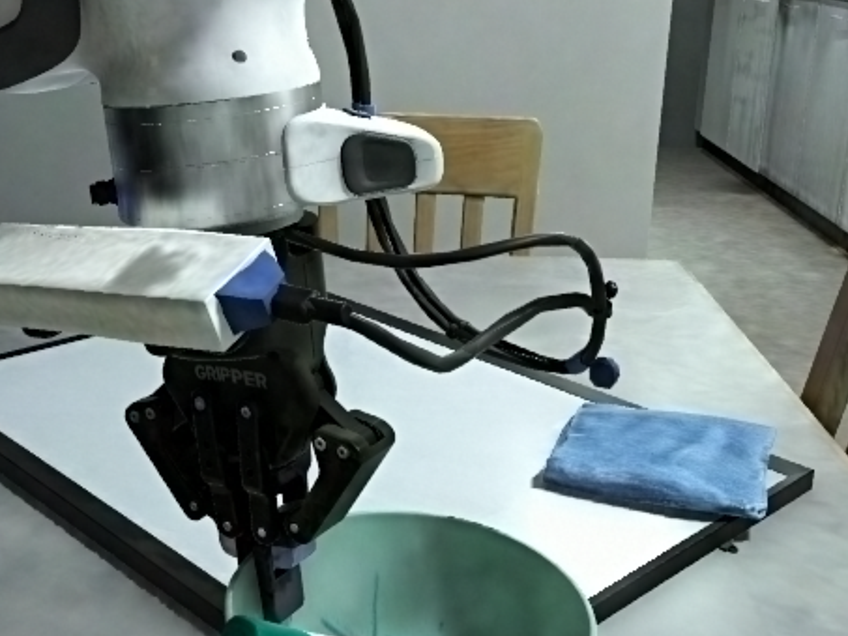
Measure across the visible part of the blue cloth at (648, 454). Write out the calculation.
Actual span ≈ 14.9 cm
Endpoints: (556, 441), (767, 471)
Span in pixels = sqrt((767 - 556)^2 + (471 - 441)^2) = 213 px
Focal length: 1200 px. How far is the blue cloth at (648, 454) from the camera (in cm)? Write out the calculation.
Depth = focal length * actual span / span in pixels = 1200 * 14.9 / 213 = 83.9 cm
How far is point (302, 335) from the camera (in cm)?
47.5
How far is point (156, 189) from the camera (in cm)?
44.8
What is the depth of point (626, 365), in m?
1.10
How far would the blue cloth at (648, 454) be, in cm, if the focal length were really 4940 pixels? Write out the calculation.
Depth = focal length * actual span / span in pixels = 4940 * 14.9 / 213 = 345.6 cm
